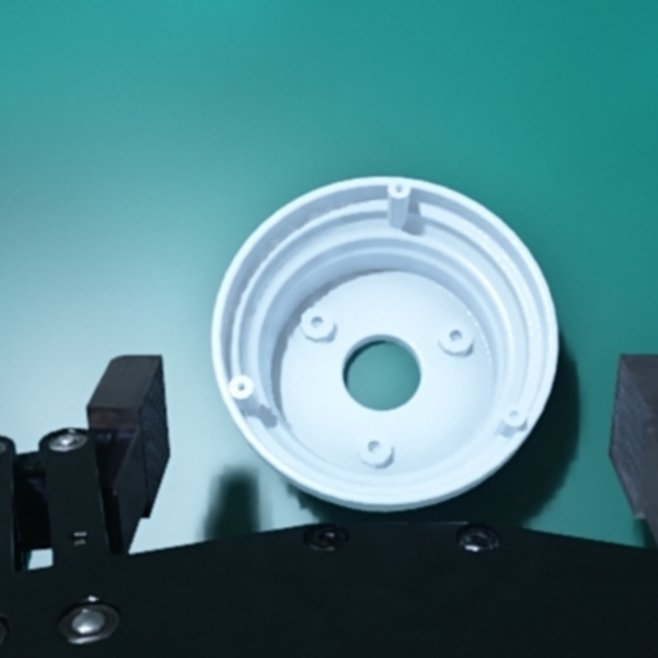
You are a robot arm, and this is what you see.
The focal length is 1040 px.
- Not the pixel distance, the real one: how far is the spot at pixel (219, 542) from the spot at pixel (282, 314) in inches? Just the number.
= 3.7
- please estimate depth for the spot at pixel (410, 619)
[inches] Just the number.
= 3.9
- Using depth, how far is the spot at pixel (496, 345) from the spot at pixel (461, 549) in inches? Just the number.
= 3.6
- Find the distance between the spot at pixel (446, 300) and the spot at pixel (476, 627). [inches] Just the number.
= 4.5
